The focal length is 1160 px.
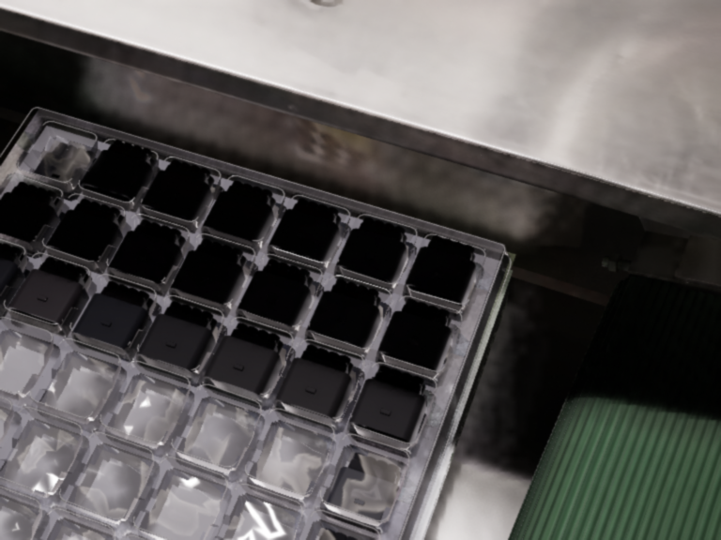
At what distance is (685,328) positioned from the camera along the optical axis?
796 mm

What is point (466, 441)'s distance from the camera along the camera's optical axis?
3.162 feet

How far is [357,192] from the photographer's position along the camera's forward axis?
1.056 meters

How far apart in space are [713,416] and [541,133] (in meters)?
0.259

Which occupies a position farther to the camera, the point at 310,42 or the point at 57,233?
the point at 57,233

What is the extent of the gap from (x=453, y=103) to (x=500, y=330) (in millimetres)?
438

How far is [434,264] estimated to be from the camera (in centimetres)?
95.4

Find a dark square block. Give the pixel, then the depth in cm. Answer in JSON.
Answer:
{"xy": [330, 374], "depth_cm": 90.0}

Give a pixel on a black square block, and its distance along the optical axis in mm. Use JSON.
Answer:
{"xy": [192, 339], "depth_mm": 918}

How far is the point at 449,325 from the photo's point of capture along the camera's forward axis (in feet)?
3.097

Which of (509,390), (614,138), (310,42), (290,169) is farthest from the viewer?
(290,169)

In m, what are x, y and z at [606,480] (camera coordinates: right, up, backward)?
(0.157, -0.134, -0.739)

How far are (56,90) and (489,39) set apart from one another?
58.9cm

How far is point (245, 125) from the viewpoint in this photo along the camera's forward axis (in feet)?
3.382

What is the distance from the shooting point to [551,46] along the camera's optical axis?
631 millimetres

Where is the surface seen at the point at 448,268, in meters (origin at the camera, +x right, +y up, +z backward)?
(0.072, 0.001, -0.951)

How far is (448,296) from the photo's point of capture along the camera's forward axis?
3.079 ft

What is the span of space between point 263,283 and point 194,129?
0.658ft

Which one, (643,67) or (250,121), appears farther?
(250,121)
